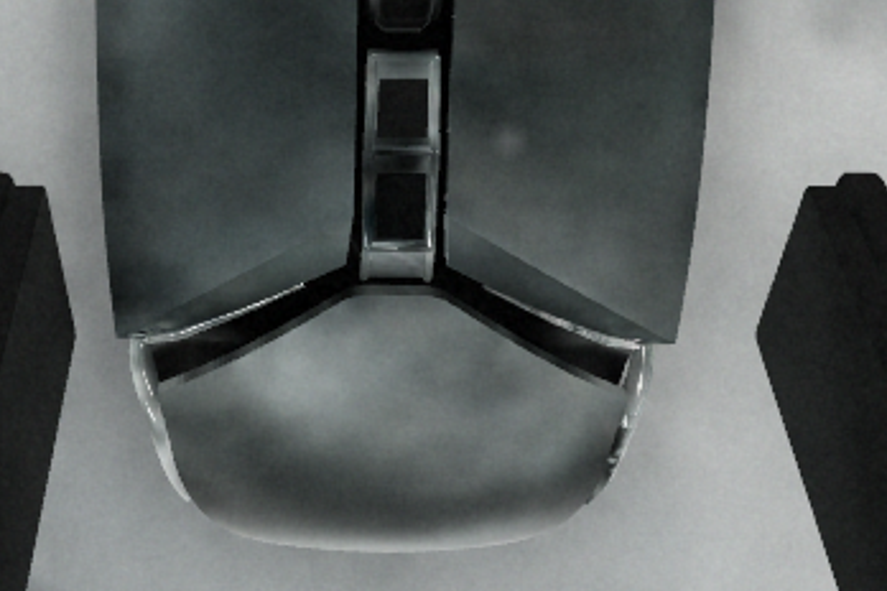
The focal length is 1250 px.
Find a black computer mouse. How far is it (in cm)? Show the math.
Pixel: (432, 108)
Edges: (99, 135), (705, 135)
Span in the image = 705 - 99 = 606 px
Real span ≈ 6.2 cm
Distance = focal length · real span / span in the image = 1250 · 6.2 / 606 = 12.8 cm
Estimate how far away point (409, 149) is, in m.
0.12
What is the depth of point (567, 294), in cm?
13.1
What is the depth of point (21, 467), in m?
0.11
